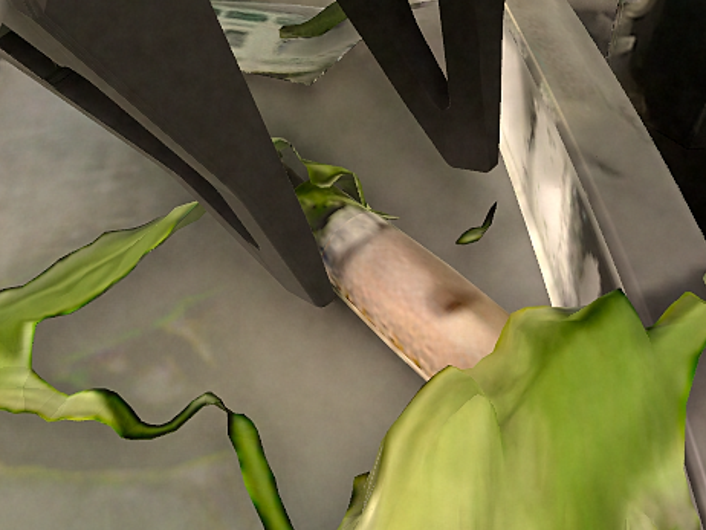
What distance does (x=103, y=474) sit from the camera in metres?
0.142

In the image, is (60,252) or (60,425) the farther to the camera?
(60,252)

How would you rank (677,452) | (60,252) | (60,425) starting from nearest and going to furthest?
(677,452), (60,425), (60,252)

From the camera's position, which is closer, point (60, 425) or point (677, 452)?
point (677, 452)

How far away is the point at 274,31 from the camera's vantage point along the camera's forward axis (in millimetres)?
245

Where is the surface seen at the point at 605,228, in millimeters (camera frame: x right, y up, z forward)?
(50, 7, 137)

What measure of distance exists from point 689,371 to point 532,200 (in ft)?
0.279

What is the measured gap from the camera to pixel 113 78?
0.079 meters

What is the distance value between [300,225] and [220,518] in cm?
6.5

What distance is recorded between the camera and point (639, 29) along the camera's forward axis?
1.273 metres

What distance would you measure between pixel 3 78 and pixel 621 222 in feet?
0.726

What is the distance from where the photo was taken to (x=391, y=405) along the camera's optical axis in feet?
0.499

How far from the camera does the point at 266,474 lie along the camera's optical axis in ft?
0.435

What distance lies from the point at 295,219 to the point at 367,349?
0.192 feet

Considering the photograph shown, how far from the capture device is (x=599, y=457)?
105mm

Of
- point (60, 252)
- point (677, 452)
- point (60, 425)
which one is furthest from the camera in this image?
point (60, 252)

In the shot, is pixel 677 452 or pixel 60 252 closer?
pixel 677 452

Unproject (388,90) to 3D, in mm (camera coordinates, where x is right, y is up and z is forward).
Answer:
(12, 56, 224)

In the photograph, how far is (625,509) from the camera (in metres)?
0.101

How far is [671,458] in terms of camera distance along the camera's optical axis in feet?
0.340

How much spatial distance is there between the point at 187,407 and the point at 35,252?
71 millimetres

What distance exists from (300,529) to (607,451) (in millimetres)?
63

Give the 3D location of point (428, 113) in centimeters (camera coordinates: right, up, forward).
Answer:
(1.6, 3.2, 14.9)
